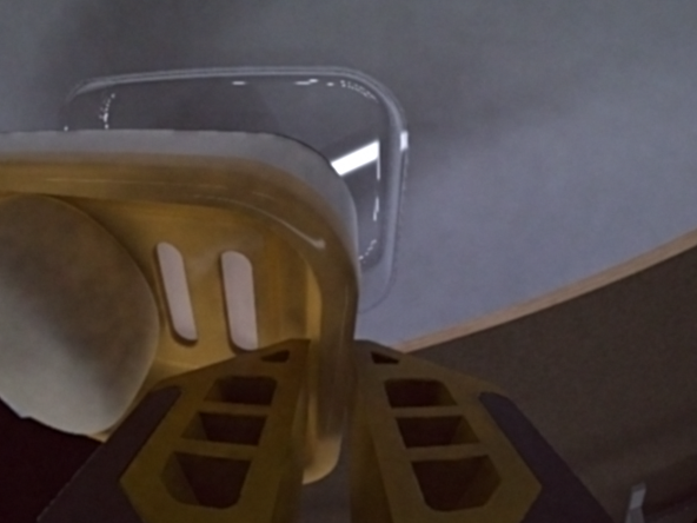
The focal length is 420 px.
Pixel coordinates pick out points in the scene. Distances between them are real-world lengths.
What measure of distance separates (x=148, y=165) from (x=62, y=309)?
0.04 meters

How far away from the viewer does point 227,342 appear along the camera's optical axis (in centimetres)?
11.1

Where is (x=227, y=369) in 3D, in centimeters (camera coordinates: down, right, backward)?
(2.0, -2.2, -7.4)

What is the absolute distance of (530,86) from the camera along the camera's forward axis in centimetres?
12.9

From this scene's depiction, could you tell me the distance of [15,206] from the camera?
7.5cm

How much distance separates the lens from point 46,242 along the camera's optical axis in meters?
0.07

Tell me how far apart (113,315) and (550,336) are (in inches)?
43.63

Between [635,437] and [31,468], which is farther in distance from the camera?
[635,437]

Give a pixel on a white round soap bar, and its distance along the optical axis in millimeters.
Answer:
(86, 320), 74 millimeters

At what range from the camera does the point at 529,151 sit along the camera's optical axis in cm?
14.3

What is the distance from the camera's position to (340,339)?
0.235 feet

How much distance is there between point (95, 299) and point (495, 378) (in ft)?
3.90

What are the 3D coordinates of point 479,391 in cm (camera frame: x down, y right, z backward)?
(2.3, 2.3, -6.8)

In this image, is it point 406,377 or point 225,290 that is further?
point 225,290

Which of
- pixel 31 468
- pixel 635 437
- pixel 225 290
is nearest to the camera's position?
pixel 225 290

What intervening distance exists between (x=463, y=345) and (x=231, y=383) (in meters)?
1.05

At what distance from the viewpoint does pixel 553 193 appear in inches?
5.96

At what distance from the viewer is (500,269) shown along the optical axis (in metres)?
0.17
